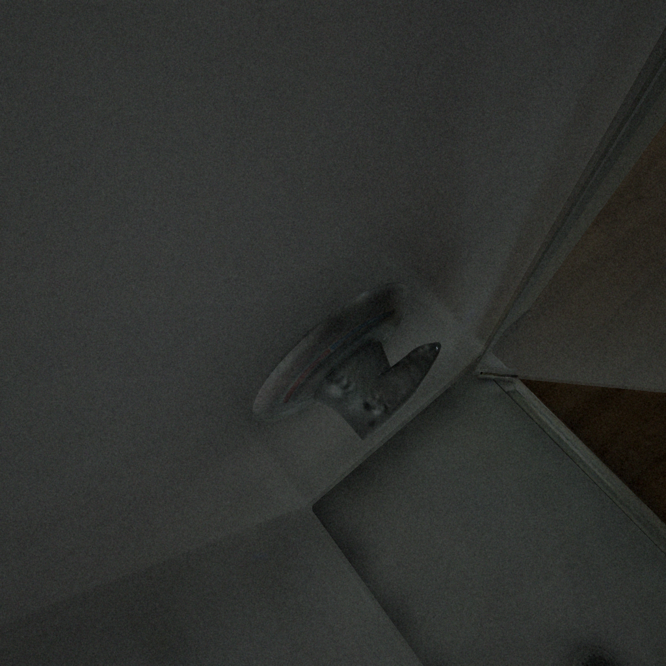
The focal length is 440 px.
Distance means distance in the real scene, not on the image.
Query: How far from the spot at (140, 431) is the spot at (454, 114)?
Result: 24.7 cm
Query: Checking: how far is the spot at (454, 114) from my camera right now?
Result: 22.6 cm
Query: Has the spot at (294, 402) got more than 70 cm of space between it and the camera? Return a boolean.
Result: false
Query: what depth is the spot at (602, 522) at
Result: 120.1 cm
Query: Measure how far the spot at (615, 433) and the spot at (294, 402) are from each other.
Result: 124.1 cm
